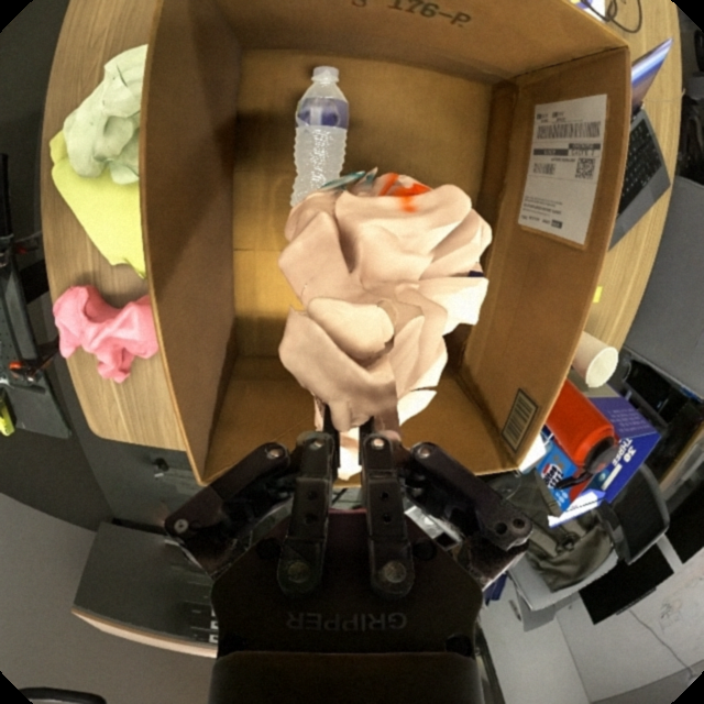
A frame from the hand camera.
(1) How far does the arm still need to advance before the fingertips are even with the clear plastic water bottle at (329, 105)?
[A] 25 cm [B] 54 cm
Solution: A
(2) With respect to the gripper, is the clear plastic water bottle at (329, 105) located on the left or on the right?
[A] left [B] right
Solution: A
(3) How should the TCP move vertically in its camera image, up or down, to point straight at the clear plastic water bottle at (329, 105)?
[A] up [B] down
Solution: A
